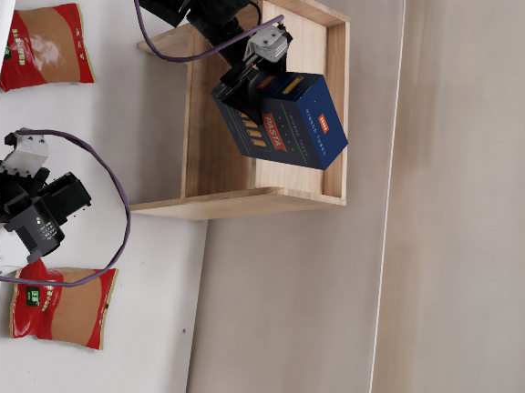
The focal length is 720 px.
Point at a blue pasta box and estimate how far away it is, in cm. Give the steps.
Position in the image: (293, 104)
Edges: (261, 70), (297, 165)
Size in the image = √((297 - 261)² + (165 - 70)²) = 102 px
Actual size ≈ 17.1 cm
Distance = focal length × actual size / size in the image = 720 × 17.1 / 102 = 120.7 cm
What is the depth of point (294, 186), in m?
1.425
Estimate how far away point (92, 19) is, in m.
1.622
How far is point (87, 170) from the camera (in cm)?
158.2
